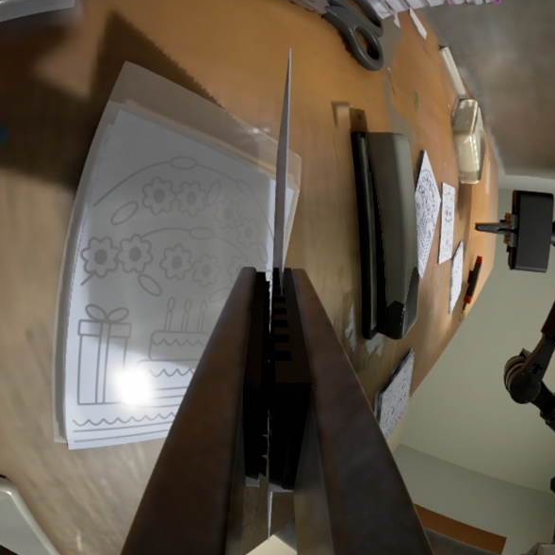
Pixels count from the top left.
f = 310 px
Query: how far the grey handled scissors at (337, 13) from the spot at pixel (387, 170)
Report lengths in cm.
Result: 11.9 cm
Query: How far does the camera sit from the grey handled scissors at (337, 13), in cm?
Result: Estimated at 15.2 cm.
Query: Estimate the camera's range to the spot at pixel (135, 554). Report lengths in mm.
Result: 12 mm from the camera.
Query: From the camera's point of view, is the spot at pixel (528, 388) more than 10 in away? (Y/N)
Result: Y
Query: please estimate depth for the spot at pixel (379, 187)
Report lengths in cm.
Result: 20.0 cm, roughly.
